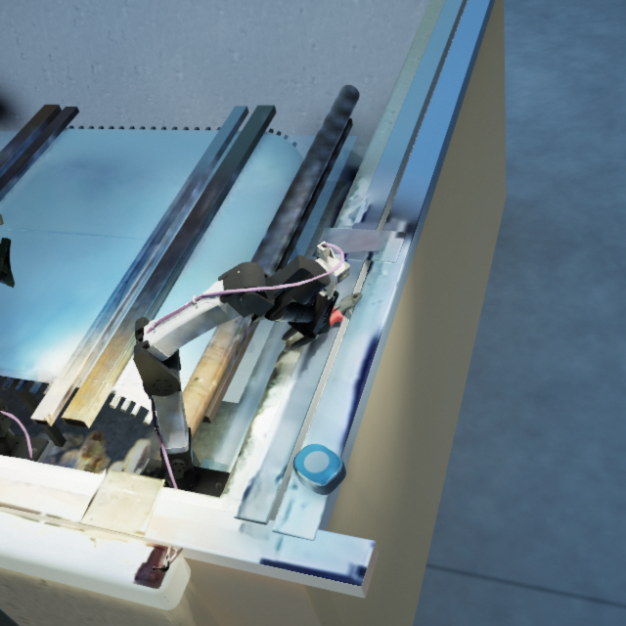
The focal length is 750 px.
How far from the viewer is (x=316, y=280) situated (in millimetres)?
1267

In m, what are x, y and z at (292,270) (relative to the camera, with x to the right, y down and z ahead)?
(-0.034, -0.072, 1.270)

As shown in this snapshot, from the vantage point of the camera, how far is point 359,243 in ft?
5.54

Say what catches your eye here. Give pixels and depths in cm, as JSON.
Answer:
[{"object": "brown rectangular beam", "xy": [117, 358], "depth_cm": 208.0}, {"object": "brown pipe", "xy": [303, 185], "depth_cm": 236.9}, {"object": "red handled pliers", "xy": [346, 305], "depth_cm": 152.6}, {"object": "small rounded container", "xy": [324, 462], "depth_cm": 125.0}, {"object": "long grey beam", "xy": [52, 407], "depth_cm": 200.7}, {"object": "flat grey strip", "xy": [369, 242], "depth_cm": 168.4}]

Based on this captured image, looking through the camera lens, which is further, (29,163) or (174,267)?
(29,163)

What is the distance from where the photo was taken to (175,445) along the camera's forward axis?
59.99 inches

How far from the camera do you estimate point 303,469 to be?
4.094ft

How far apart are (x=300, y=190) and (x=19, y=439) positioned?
1107mm

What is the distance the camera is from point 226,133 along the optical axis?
9.199 feet

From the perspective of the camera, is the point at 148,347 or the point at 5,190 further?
the point at 5,190

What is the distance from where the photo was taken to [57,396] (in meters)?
2.03

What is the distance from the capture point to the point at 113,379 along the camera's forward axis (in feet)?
6.73

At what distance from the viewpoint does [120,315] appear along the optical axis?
224.9cm

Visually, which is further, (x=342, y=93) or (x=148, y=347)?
(x=342, y=93)

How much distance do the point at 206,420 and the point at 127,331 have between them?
1.402 ft

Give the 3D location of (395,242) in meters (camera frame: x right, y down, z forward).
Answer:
(0.185, -0.158, 1.666)

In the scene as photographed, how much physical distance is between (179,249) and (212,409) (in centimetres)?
66.4

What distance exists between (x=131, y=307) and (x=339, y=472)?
1.17m
